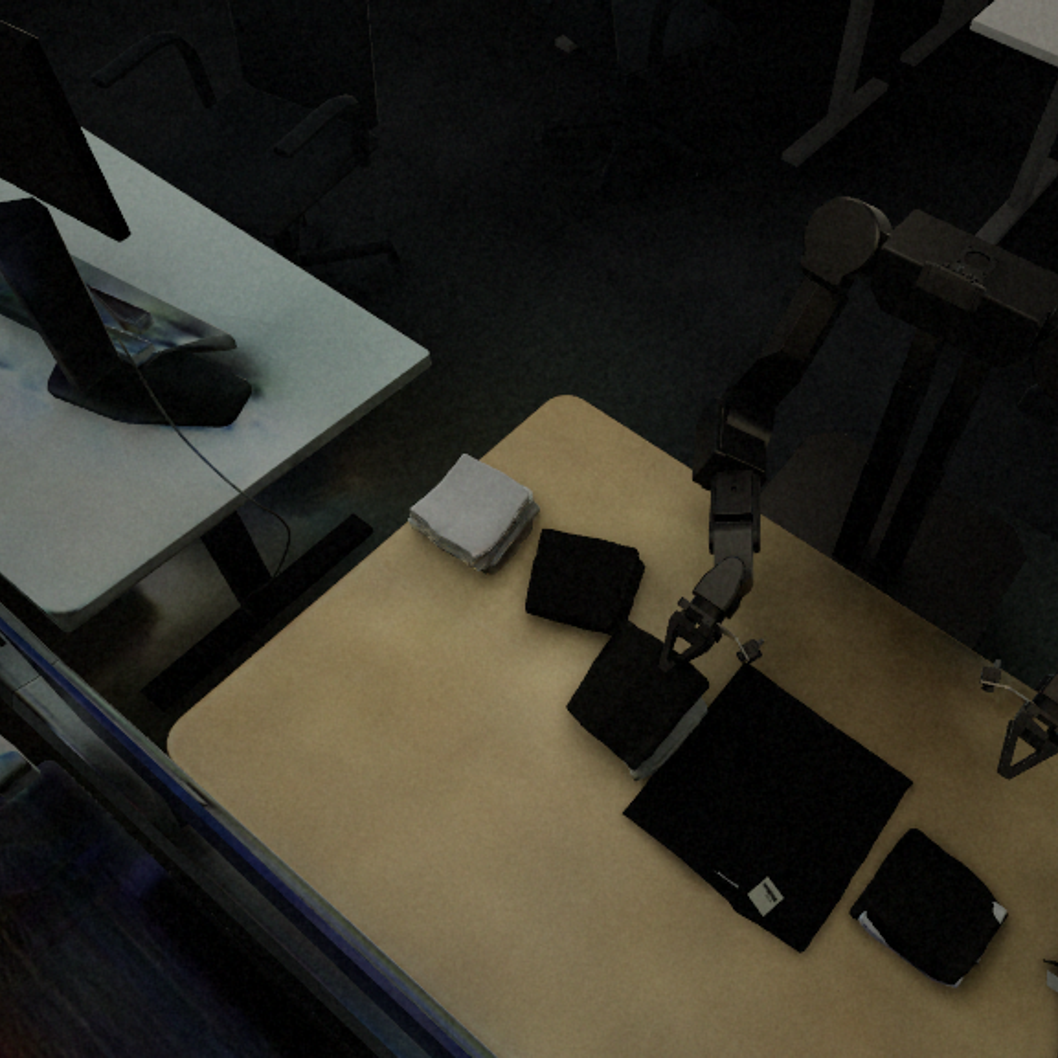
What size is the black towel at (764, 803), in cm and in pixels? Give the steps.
Real size ~ 30.9 cm
Edge pixels: (681, 744), (857, 869)
Size in the image = sqrt((857 - 681)**2 + (869 - 744)**2) = 216 px
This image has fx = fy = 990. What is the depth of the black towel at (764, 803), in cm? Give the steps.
Depth = focal length * real size / size in the image = 990 * 30.9 / 216 = 141.6 cm
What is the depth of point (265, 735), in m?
1.474
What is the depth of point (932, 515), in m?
2.403
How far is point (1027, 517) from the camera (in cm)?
272.6
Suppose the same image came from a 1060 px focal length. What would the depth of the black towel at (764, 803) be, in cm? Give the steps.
Depth = focal length * real size / size in the image = 1060 * 30.9 / 216 = 151.6 cm
